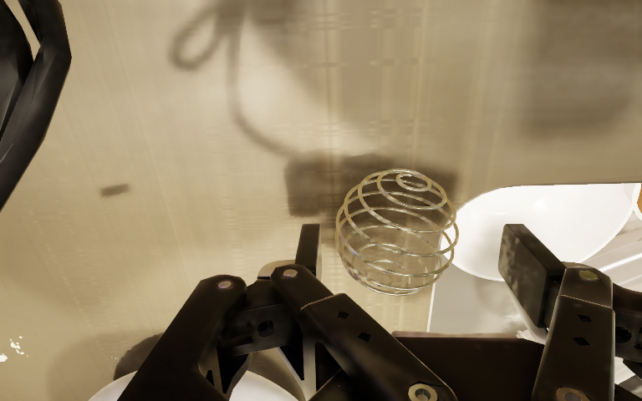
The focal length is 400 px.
From the silver spring @ (400, 170) to point (221, 132) it is 8.1 centimeters.
The distance from the camera to the silver spring @ (400, 170) is 16.9 centimeters.
The real-world distance between point (9, 275) and point (560, 105) is approximately 30.0 centimeters.
In camera coordinates, point (532, 92) has a depth of 16.7 centimeters.
Seen from the camera, point (636, 385) lies at a depth of 51.2 centimeters.
Point (9, 275) and point (221, 132) differ in depth, and the closer of them is point (221, 132).
